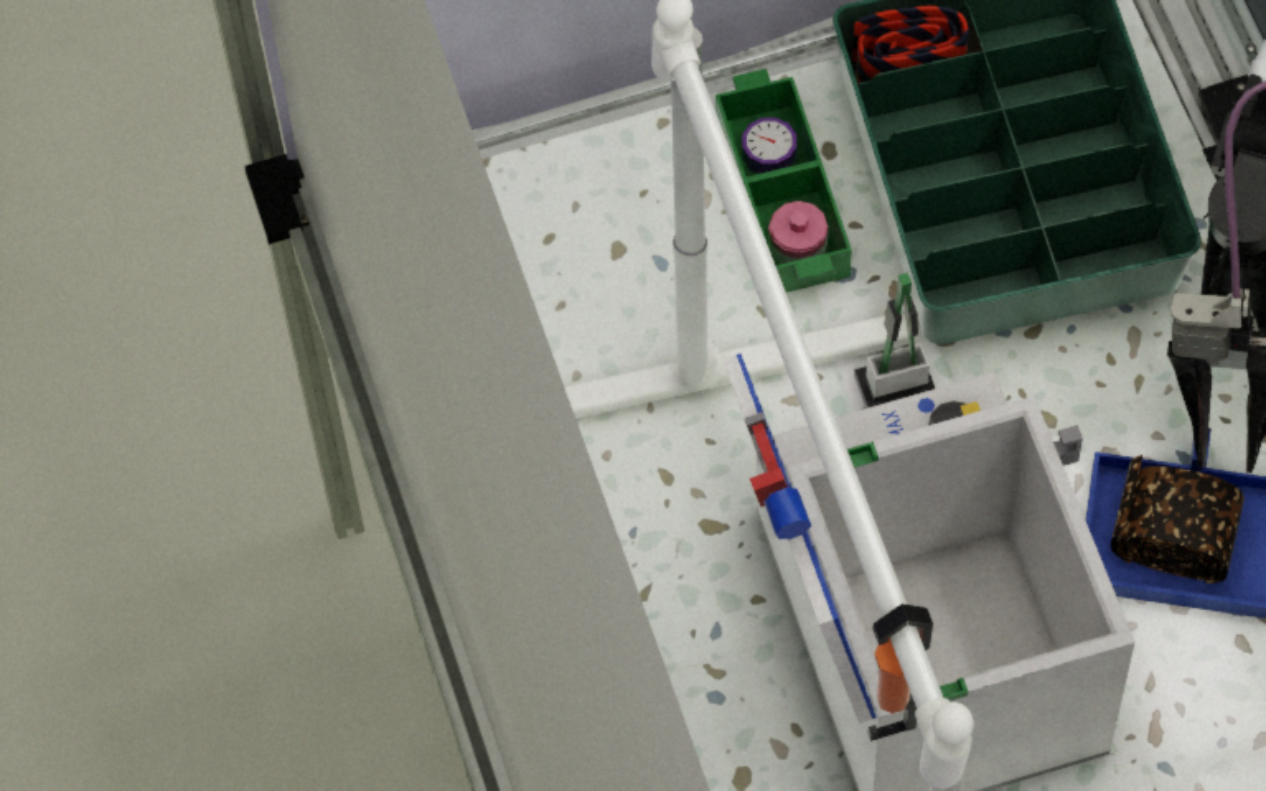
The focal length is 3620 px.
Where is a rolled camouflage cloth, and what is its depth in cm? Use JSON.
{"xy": [1176, 518], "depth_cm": 284.7}
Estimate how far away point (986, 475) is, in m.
2.788
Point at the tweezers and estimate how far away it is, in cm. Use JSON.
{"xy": [912, 332], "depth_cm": 286.9}
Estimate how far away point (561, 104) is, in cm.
313.7
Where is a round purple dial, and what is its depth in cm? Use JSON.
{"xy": [775, 135], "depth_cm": 306.0}
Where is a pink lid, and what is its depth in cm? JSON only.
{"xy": [803, 226], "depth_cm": 299.5}
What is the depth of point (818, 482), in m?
2.710
